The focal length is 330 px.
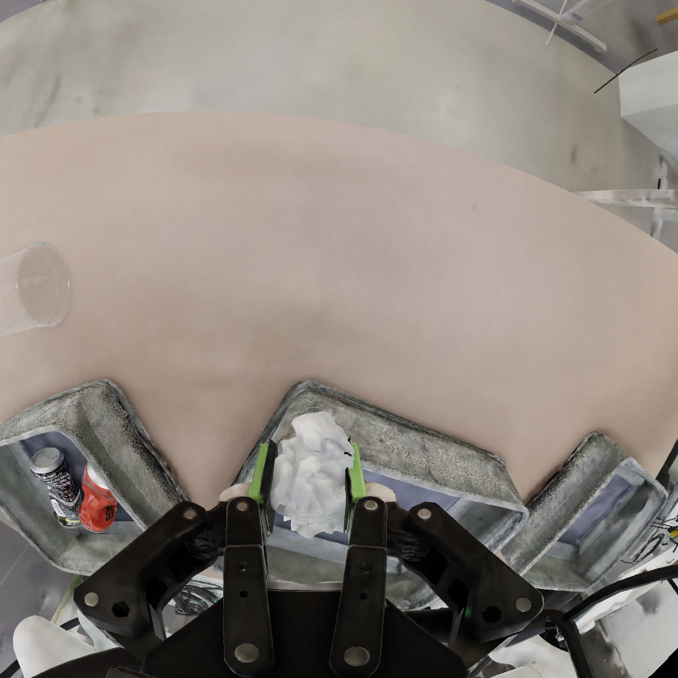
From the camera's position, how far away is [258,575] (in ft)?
0.25

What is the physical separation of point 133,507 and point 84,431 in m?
0.08

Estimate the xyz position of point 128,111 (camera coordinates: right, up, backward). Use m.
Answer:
(-0.793, 0.870, -0.883)

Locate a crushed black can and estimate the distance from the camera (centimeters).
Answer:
[47,467], 26.9 centimeters

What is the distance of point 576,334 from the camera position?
0.30 metres

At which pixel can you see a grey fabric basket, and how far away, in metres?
(590, 537), 0.421 metres

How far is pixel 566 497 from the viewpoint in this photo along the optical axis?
12.80 inches

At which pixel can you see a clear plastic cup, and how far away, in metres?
[31,290], 0.205 metres

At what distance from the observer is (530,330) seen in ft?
0.97

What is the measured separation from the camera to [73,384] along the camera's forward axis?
0.945ft

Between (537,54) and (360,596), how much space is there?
1.73 meters

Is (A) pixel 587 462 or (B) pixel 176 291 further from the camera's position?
(A) pixel 587 462

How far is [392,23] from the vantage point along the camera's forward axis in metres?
0.84

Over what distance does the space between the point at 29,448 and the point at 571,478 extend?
0.73m

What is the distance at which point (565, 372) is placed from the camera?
12.42 inches

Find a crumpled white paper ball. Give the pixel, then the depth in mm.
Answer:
(301,477), 124 mm

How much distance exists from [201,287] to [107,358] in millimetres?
134

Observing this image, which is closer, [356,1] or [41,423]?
[41,423]

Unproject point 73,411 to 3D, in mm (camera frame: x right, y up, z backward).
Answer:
(-236, -69, -229)

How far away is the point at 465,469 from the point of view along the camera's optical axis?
0.912 feet

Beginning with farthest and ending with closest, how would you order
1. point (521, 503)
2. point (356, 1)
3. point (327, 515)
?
point (356, 1) > point (521, 503) > point (327, 515)
